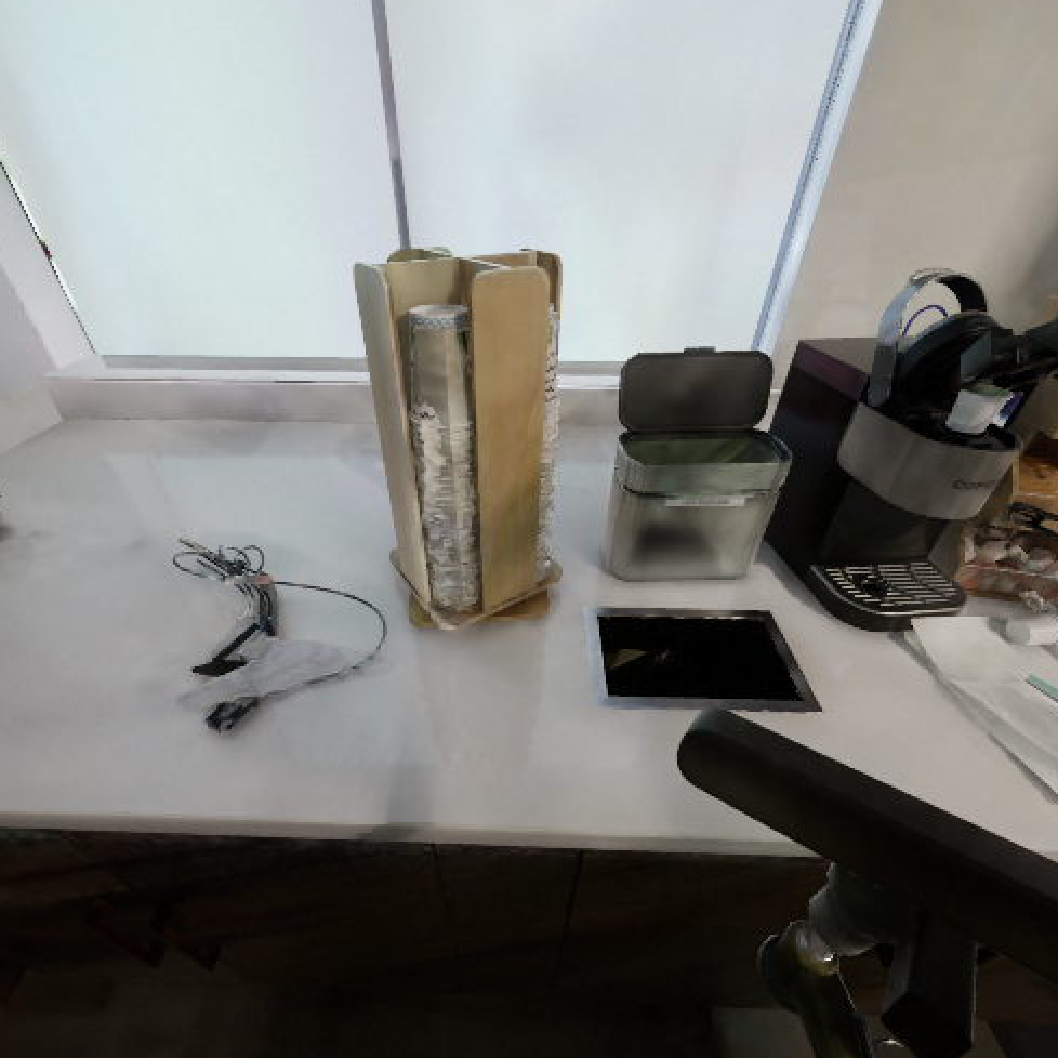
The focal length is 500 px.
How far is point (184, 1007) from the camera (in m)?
1.072
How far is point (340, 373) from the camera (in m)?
1.336
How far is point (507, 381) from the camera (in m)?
0.546
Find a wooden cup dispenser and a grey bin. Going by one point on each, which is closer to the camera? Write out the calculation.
Wooden cup dispenser: at (520, 329), depth: about 52.2 cm
Grey bin: at (712, 511), depth: about 74.8 cm
Comparison: 52.2 < 74.8
Closer to the camera: wooden cup dispenser
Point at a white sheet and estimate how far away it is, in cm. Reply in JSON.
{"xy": [948, 645], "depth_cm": 70.5}
